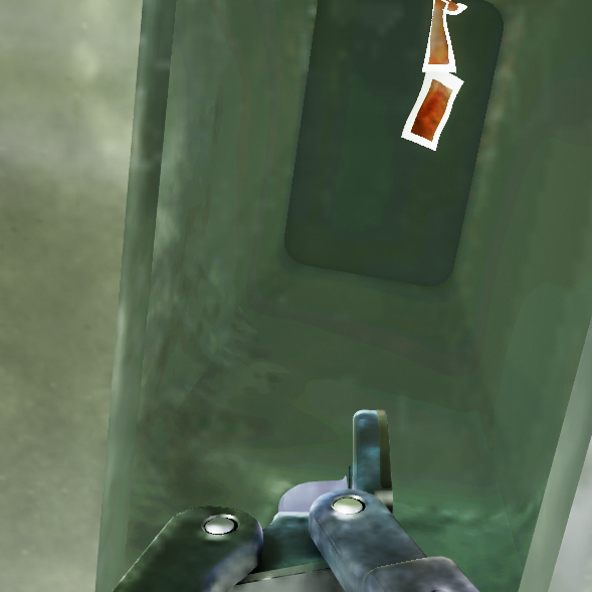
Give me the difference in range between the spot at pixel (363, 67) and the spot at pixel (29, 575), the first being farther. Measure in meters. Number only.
0.662
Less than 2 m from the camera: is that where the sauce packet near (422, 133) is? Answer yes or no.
Yes.
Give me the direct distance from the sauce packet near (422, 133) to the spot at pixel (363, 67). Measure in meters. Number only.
0.101
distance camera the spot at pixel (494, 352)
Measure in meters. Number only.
0.631
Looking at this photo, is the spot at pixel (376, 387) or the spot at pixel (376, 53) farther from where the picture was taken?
spot at pixel (376, 53)
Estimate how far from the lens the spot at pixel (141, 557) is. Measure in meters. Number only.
0.107
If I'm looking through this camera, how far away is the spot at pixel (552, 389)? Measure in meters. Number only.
0.447
